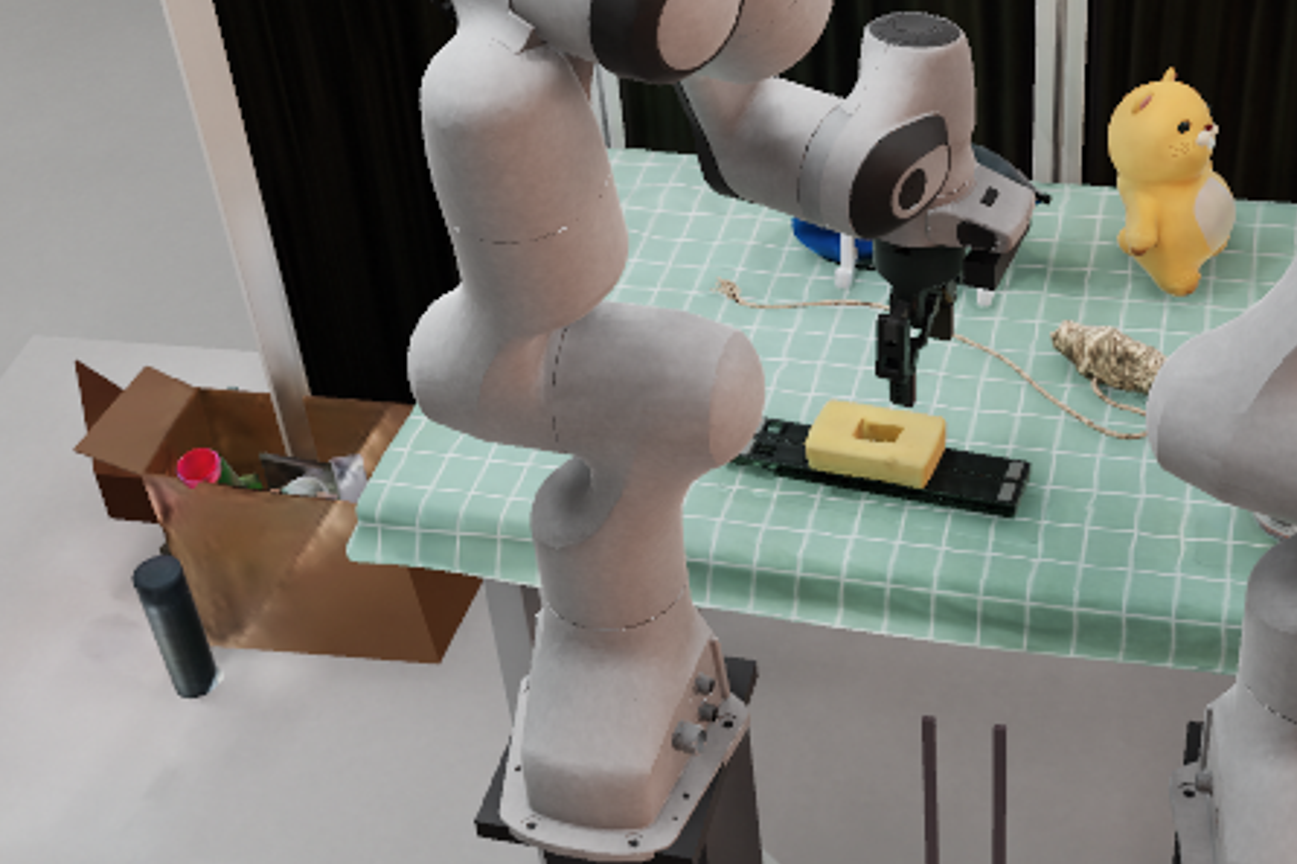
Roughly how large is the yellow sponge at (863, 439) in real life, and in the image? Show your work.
Physical size: about 11.7 cm
Endpoints: (809, 430), (941, 454)
Size in pixels = sqrt((941 - 809)^2 + (454 - 430)^2) = 134 px
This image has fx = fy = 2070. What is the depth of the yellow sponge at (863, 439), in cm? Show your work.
Depth = focal length * physical size / size in pixels = 2070 * 11.7 / 134 = 180.7 cm
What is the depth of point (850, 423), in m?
1.820
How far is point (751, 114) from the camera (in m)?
1.549
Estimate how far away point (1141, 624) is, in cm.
167.0
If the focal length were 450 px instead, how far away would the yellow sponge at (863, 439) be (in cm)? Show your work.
Depth = focal length * physical size / size in pixels = 450 * 11.7 / 134 = 39.3 cm
